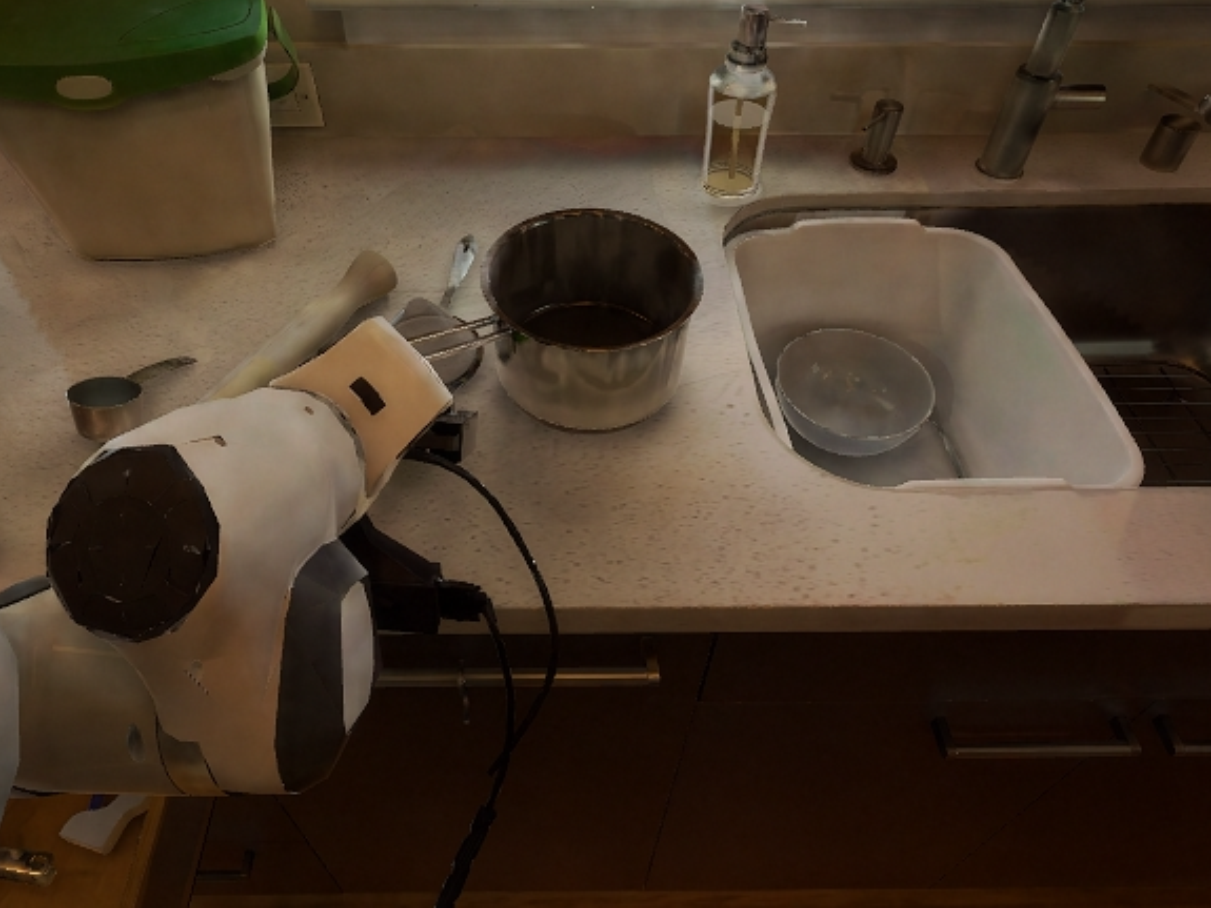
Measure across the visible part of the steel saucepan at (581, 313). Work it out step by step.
Real size ≈ 17.9 cm
Edges: (483, 259), (682, 369)
Apparent size = sqrt((682 - 483)^2 + (369 - 259)^2) = 227 px
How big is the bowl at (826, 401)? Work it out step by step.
Real size ≈ 17.3 cm
Edges: (777, 391), (934, 391)
Apparent size = 934 - 777 = 157 px
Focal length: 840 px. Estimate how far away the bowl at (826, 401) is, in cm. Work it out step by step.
Depth = focal length * real size / apparent size = 840 * 17.3 / 157 = 92.6 cm
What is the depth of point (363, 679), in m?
0.39
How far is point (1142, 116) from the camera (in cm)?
98.6
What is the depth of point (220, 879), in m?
1.01
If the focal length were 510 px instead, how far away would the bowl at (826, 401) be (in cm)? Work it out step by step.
Depth = focal length * real size / apparent size = 510 * 17.3 / 157 = 56.2 cm
